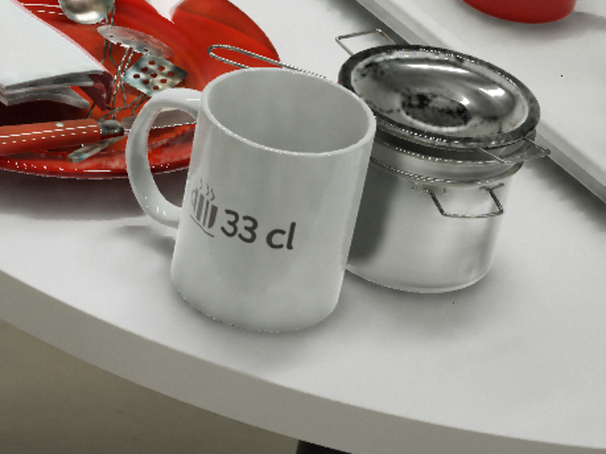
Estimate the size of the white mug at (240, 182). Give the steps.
Physical size ≈ 12.1 cm
Endpoints: (211, 317), (266, 67)
Size in pixels = √((266 − 211)² + (317 − 67)²) = 256 px
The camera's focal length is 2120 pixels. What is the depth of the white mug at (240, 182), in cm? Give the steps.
Depth = focal length × physical size / size in pixels = 2120 × 12.1 / 256 = 100.2 cm
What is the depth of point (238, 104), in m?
1.004
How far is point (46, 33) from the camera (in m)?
1.125
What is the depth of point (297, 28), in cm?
125.7
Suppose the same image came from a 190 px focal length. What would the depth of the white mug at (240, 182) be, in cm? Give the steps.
Depth = focal length × physical size / size in pixels = 190 × 12.1 / 256 = 9.0 cm
